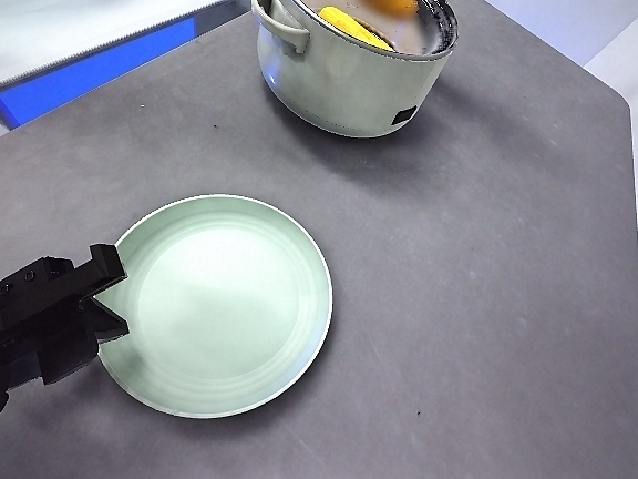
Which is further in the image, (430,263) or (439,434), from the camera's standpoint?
(430,263)

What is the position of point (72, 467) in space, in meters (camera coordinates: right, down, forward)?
(-0.169, 0.157, 0.215)

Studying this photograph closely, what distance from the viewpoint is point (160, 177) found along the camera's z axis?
12.86 inches

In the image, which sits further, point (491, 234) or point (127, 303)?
point (491, 234)

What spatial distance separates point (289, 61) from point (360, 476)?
1.372ft

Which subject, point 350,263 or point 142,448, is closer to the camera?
point 142,448

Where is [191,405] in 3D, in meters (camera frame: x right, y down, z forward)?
(-0.096, 0.125, 0.234)

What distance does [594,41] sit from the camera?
1.150m

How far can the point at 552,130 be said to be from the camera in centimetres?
60.7

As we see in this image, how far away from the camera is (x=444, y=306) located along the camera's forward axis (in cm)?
35.3

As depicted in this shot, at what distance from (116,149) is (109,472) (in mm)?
289

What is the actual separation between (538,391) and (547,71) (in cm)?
76.7

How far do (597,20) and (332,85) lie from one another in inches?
56.48

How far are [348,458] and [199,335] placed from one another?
6.52 inches

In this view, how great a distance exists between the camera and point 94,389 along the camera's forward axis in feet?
0.774

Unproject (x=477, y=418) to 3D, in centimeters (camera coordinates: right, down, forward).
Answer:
(16.3, 18.2, 30.5)

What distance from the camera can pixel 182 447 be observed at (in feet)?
0.770

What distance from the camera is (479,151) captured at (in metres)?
0.505

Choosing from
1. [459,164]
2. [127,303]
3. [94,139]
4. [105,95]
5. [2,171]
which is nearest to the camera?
[127,303]

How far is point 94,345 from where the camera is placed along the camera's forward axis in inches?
6.15

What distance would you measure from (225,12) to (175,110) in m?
1.747

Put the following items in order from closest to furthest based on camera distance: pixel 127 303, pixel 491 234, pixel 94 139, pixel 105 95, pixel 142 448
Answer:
pixel 142 448 → pixel 127 303 → pixel 94 139 → pixel 105 95 → pixel 491 234

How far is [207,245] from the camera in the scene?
0.999 ft
